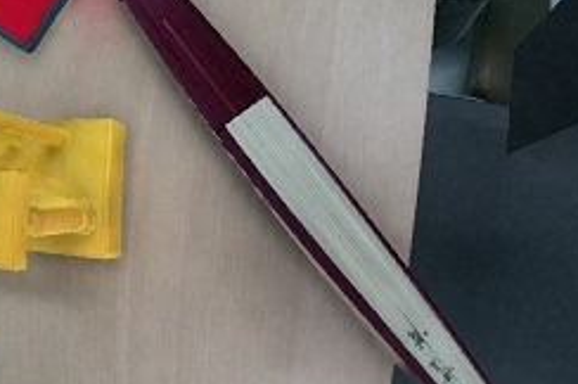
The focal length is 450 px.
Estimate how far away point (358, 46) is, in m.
0.229
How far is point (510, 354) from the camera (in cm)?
74.1
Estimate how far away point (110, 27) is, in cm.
23.1
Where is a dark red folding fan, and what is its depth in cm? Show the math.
Pixel: (259, 131)
Edge pixels: (273, 213), (330, 168)
Size in pixels = √((330 − 273)² + (213 − 168)²) = 73 px
Real size ≈ 3.3 cm
Depth = focal length × real size / size in pixels = 450 × 3.3 / 73 = 20.3 cm
